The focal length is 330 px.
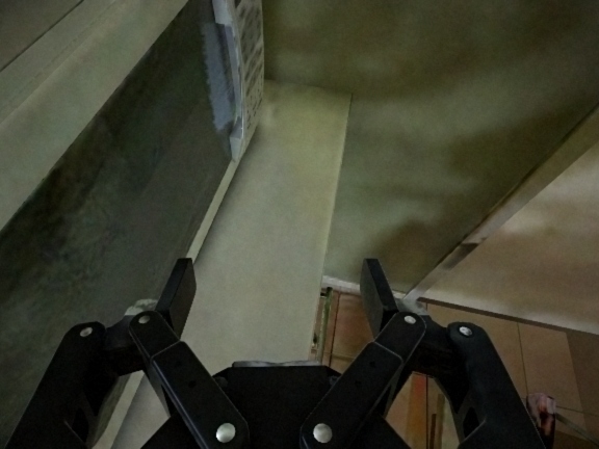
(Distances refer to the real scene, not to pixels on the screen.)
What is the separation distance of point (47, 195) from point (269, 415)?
15.9 centimetres

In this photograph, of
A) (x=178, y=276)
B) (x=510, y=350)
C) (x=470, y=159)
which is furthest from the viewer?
(x=510, y=350)

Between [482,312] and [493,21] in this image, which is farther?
[482,312]

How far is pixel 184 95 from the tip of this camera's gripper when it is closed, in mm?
187

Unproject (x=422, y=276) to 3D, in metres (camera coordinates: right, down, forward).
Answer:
(0.439, 0.189, 1.221)

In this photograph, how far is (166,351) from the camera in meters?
0.106

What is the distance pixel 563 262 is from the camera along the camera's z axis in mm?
1002

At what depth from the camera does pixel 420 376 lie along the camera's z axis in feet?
4.115

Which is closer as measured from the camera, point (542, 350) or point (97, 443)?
point (97, 443)

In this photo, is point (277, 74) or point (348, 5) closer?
point (348, 5)

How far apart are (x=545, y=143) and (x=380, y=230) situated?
45.7cm

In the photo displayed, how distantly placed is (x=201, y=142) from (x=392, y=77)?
1.328 ft

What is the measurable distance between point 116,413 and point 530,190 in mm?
836

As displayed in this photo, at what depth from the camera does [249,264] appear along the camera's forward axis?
0.439m

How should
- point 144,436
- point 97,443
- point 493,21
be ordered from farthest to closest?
1. point 493,21
2. point 144,436
3. point 97,443

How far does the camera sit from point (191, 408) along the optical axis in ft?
0.298

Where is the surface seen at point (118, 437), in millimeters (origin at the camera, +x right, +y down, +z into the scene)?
(-187, 218, 331)

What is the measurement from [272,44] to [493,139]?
45.6 centimetres

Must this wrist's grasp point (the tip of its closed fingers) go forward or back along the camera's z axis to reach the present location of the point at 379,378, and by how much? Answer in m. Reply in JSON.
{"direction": "back", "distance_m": 0.080}

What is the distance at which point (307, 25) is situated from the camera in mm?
540

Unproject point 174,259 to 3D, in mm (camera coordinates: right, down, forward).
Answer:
(-130, 36, 335)

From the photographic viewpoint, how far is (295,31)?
55.1 cm

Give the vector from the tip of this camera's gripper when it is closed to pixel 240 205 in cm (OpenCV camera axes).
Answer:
(-7.6, -4.6, 30.4)

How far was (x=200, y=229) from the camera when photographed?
0.395 meters

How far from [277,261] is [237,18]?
28.5 cm

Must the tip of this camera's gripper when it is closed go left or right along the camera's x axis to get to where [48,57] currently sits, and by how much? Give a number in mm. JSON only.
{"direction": "left", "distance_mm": 117}

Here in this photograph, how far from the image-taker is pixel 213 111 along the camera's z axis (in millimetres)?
351
